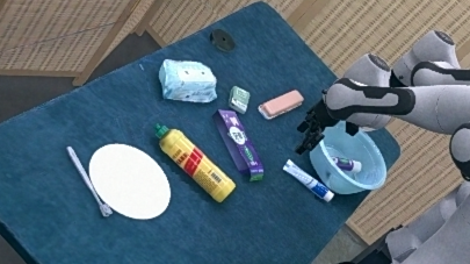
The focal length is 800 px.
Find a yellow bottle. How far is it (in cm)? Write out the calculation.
Location: (203, 166)
Opposite edges: (164, 133), (228, 195)
Size in the image = sqrt((228 - 164)^2 + (195 - 133)^2) = 89 px
True size ≈ 21.6 cm
Depth = focal length * true size / size in the image = 800 * 21.6 / 89 = 194.2 cm
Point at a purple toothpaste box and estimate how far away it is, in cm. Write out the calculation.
Location: (251, 162)
Opposite edges: (221, 110), (256, 180)
Size in the image = sqrt((256 - 221)^2 + (180 - 110)^2) = 78 px
True size ≈ 21.8 cm
Depth = focal length * true size / size in the image = 800 * 21.8 / 78 = 223.6 cm
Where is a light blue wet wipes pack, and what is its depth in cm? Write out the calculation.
Location: (199, 84)
Opposite edges: (159, 78), (215, 83)
Size in the image = sqrt((215 - 159)^2 + (83 - 78)^2) = 56 px
True size ≈ 15.2 cm
Depth = focal length * true size / size in the image = 800 * 15.2 / 56 = 217.1 cm
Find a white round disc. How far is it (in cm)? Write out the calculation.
Location: (111, 176)
Opposite edges: (98, 150), (161, 213)
Size in the image = sqrt((161 - 98)^2 + (213 - 150)^2) = 89 px
True size ≈ 20.4 cm
Depth = focal length * true size / size in the image = 800 * 20.4 / 89 = 183.4 cm
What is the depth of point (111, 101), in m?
1.97
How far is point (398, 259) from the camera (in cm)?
227.7
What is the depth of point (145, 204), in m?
1.83
